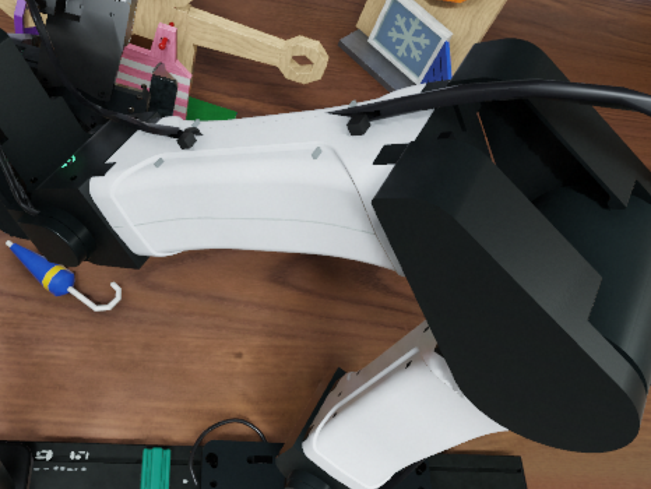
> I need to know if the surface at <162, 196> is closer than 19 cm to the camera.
no
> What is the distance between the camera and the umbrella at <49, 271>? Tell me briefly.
59.8 cm.
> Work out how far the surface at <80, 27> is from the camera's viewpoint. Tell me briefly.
43.8 cm, roughly.
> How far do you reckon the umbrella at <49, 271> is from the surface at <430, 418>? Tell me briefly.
It's about 40.3 cm.
